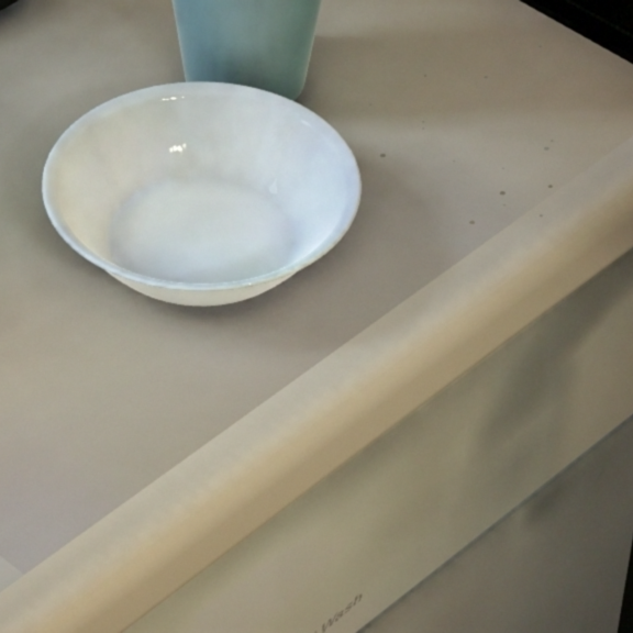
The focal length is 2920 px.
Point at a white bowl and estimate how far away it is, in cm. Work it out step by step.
Pixel: (271, 186)
Edge pixels: (43, 193), (360, 193)
Size in the image = 360 - 43 = 317 px
Actual size ≈ 13.5 cm
Distance from the camera = focal length · actual size / size in the image = 2920 · 13.5 / 317 = 124.4 cm
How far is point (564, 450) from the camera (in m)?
1.42
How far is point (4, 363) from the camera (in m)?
1.22
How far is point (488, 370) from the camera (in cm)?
131.5
